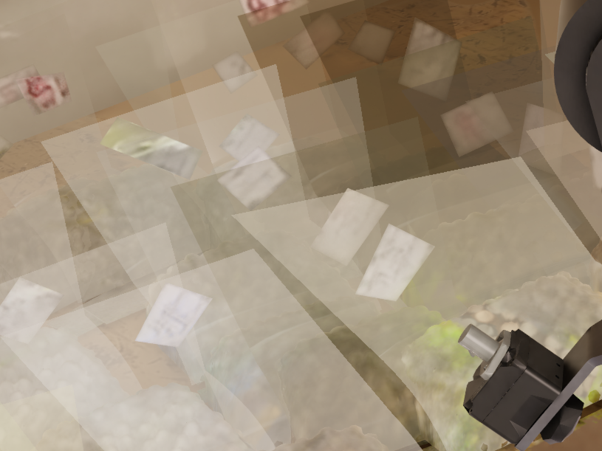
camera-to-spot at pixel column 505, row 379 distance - 69.4 cm
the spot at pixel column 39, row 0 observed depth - 127.2 cm
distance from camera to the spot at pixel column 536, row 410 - 69.9 cm
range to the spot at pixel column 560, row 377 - 70.2 cm
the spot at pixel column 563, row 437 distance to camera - 70.4 cm
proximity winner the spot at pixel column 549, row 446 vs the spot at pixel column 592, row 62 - The spot at pixel column 592, row 62
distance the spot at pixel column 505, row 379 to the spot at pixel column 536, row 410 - 1.5 cm
